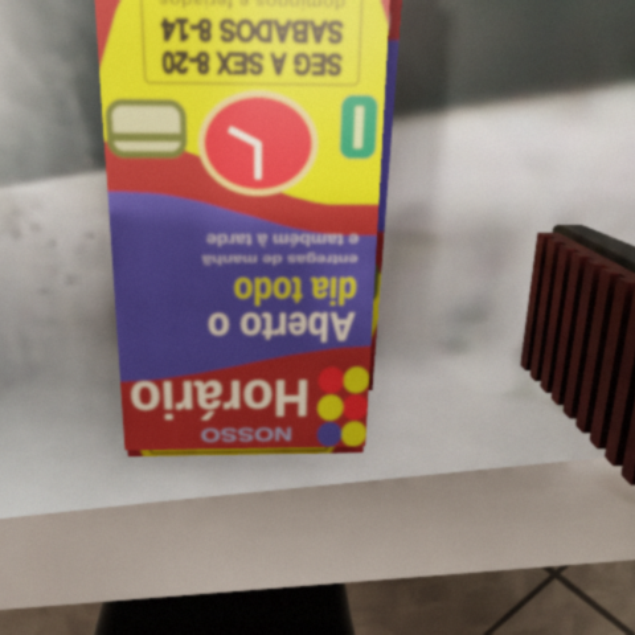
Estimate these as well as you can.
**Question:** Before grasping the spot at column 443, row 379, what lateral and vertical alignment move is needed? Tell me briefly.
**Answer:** Slide 0.052 m right and 0.045 m down.

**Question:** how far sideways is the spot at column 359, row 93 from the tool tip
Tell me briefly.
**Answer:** Around 0.021 m right.

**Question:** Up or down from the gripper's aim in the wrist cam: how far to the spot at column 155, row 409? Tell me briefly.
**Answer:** 0.033 m down.

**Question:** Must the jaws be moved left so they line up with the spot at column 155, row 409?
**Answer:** Yes

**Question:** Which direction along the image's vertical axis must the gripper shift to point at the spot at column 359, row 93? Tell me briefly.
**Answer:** Up in the wrist-cam view.

